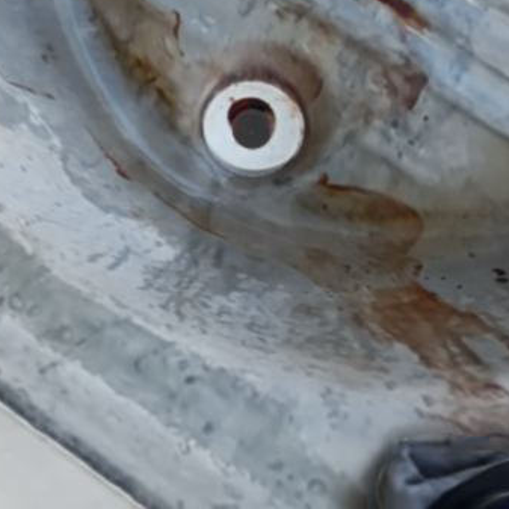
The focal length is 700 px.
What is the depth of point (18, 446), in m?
0.231
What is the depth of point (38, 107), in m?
0.411
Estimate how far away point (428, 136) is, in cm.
41.7
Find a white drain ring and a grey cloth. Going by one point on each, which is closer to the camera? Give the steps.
White drain ring: at (216, 127), depth ≈ 45.9 cm
Grey cloth: at (447, 481), depth ≈ 26.2 cm
Depths: 26.2 < 45.9
Answer: grey cloth
